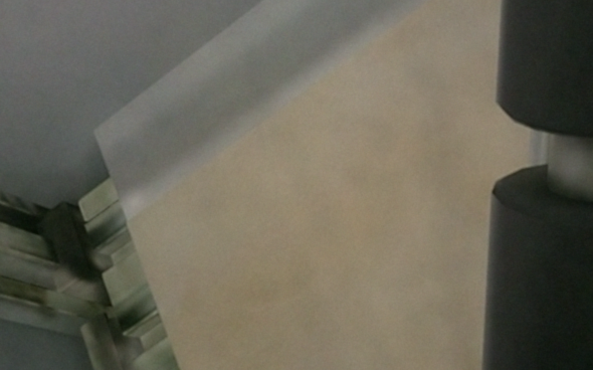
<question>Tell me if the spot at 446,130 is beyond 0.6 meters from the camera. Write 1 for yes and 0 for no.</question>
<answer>0</answer>
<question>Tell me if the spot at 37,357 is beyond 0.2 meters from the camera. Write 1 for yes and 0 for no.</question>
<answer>1</answer>
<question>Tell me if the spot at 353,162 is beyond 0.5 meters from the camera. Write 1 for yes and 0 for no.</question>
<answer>0</answer>
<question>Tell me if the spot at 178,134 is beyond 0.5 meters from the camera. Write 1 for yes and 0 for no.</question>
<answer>0</answer>
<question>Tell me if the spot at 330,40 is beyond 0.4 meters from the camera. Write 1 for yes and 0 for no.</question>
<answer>0</answer>
